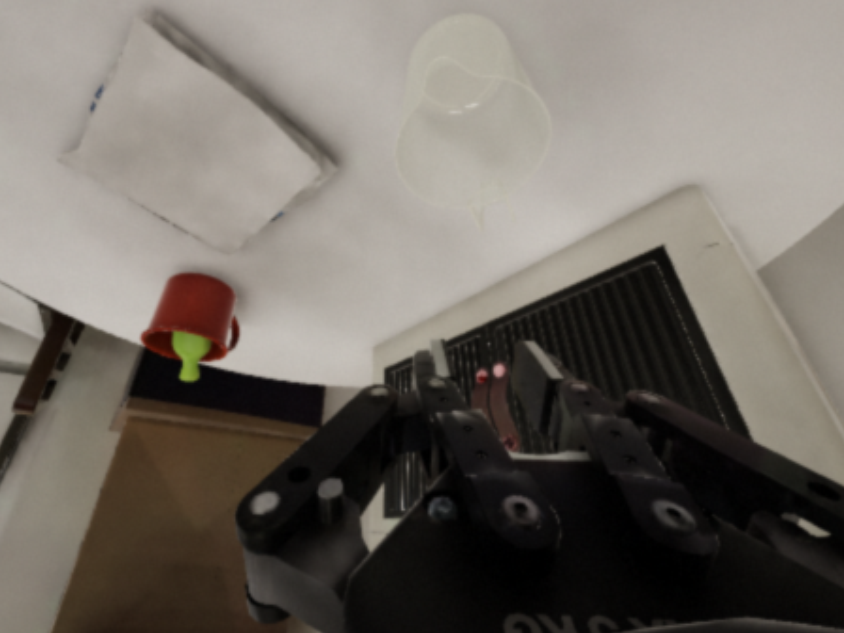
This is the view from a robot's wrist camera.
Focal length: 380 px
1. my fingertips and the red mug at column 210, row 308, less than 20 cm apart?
no
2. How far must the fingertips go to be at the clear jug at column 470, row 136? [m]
approx. 0.173 m
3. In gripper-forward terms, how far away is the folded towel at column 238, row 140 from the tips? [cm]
approx. 14.3 cm
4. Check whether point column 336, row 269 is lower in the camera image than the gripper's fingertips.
no
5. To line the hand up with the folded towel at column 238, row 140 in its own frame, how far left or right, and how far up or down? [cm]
15.0 cm left / 10.5 cm up
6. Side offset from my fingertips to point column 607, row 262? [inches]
6.6 in right
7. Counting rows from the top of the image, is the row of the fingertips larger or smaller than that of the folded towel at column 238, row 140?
larger
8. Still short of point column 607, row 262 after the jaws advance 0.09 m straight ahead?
yes
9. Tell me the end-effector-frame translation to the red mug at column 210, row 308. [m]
0.247 m left / 0.058 m down / 0.256 m forward
